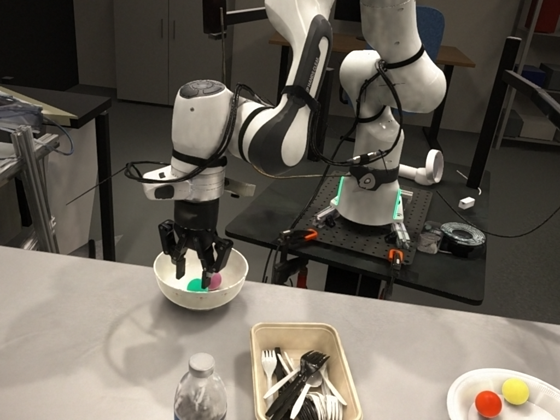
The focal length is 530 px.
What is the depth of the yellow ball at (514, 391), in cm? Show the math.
Actual size ≈ 3.9 cm
Edges: (506, 400), (524, 382)
Size in pixels = √((524 - 506)² + (400 - 382)²) = 25 px
Distance = focal length × actual size / size in pixels = 530 × 3.9 / 25 = 82.7 cm
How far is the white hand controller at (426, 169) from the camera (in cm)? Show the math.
Actual size ≈ 12.0 cm
Edges: (408, 178), (443, 162)
Size in pixels = √((443 - 408)² + (178 - 162)²) = 38 px
Distance = focal length × actual size / size in pixels = 530 × 12.0 / 38 = 167.4 cm
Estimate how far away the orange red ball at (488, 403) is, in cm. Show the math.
Actual size ≈ 3.9 cm
Edges: (488, 390), (488, 417)
Size in pixels = 417 - 390 = 27 px
Distance = focal length × actual size / size in pixels = 530 × 3.9 / 27 = 76.6 cm
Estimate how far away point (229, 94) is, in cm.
84.5
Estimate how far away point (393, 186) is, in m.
1.28
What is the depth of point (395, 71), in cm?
111.5
